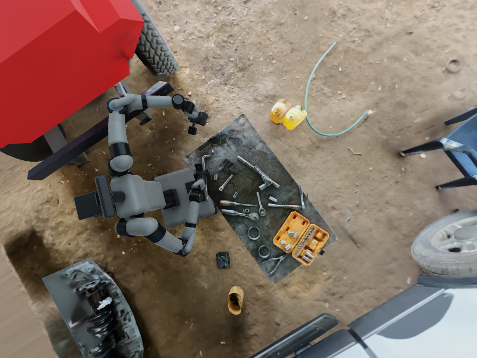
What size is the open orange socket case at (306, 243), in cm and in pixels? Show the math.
True size ≈ 30.2 cm
Opposite edges: (281, 226), (323, 254)
Size in pixels = √((323 − 281)² + (254 − 226)²) = 50 px
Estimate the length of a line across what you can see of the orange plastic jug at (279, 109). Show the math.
True size ≈ 24.9 cm
Opposite edges: (272, 122), (287, 98)
Size in pixels = √((287 − 272)² + (122 − 98)²) = 28 px
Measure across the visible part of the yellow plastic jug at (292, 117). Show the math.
True size ≈ 24.9 cm
Opposite edges: (284, 125), (305, 107)
Size in pixels = √((305 − 284)² + (125 − 107)²) = 28 px
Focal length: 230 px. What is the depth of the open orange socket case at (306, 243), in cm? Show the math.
Depth = focal length × true size / size in pixels = 230 × 30.2 / 50 = 138.9 cm
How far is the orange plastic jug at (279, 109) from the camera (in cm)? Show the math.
Depth = focal length × true size / size in pixels = 230 × 24.9 / 28 = 204.5 cm
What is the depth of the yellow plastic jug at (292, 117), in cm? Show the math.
Depth = focal length × true size / size in pixels = 230 × 24.9 / 28 = 204.5 cm
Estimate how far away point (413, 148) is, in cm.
192.3
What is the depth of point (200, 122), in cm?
131.2
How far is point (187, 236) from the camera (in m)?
1.26
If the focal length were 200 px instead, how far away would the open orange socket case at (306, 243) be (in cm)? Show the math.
Depth = focal length × true size / size in pixels = 200 × 30.2 / 50 = 120.8 cm
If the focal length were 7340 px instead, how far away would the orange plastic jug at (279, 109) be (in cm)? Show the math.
Depth = focal length × true size / size in pixels = 7340 × 24.9 / 28 = 6527.4 cm
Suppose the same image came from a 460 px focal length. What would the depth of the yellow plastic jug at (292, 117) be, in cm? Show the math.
Depth = focal length × true size / size in pixels = 460 × 24.9 / 28 = 409.1 cm
